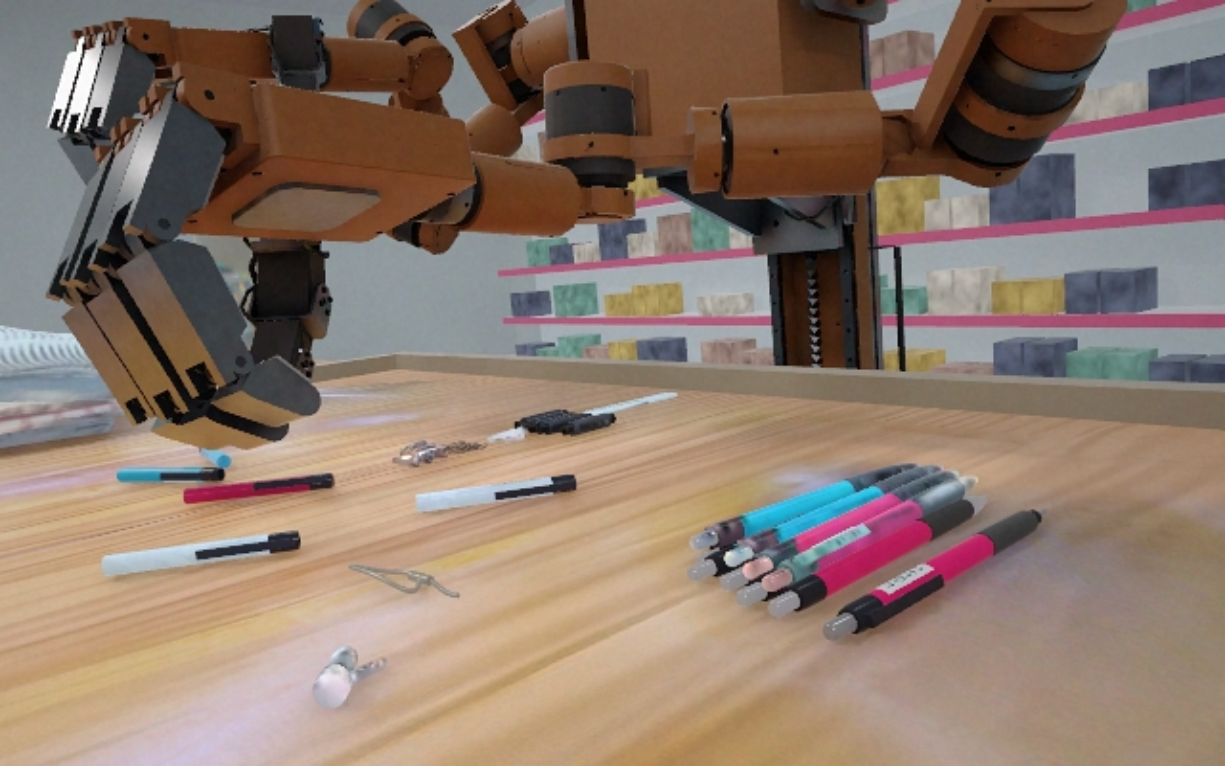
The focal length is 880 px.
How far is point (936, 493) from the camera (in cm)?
35.6
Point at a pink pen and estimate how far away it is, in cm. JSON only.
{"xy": [787, 596], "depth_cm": 28.3}
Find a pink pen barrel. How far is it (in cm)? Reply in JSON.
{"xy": [320, 483], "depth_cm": 51.9}
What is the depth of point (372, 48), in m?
0.845
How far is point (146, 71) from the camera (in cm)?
66.3
